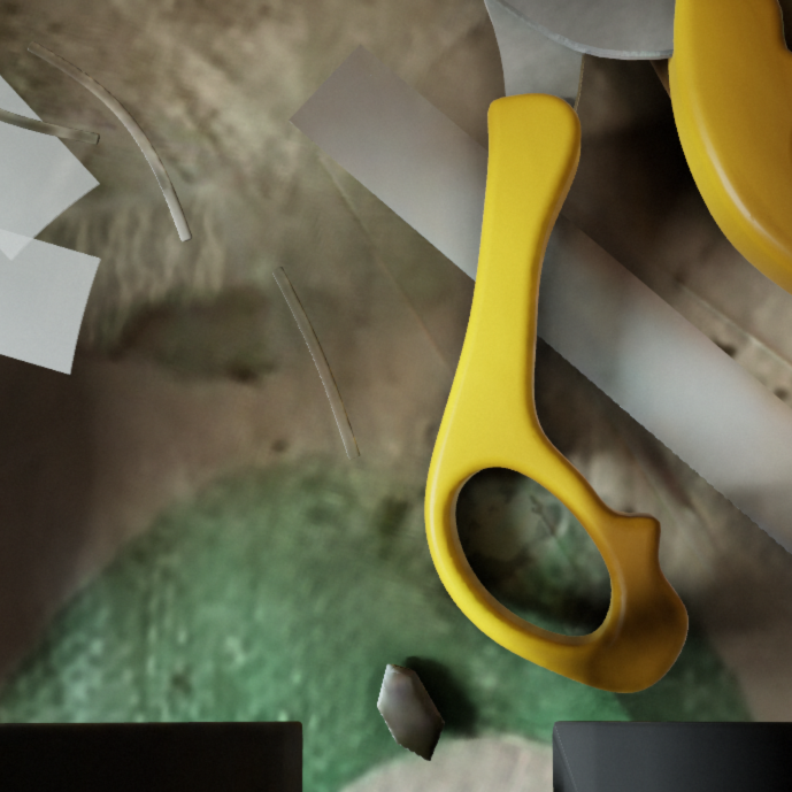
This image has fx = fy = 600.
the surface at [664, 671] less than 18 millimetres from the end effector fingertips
nope
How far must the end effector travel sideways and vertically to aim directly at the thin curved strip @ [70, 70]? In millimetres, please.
left: 65, then up: 116
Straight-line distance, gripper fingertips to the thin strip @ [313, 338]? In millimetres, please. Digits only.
73
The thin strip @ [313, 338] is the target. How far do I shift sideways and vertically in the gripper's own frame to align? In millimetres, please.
left: 19, then up: 64
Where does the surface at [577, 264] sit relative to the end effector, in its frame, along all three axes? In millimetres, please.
right: 31, then up: 78, then forward: 29
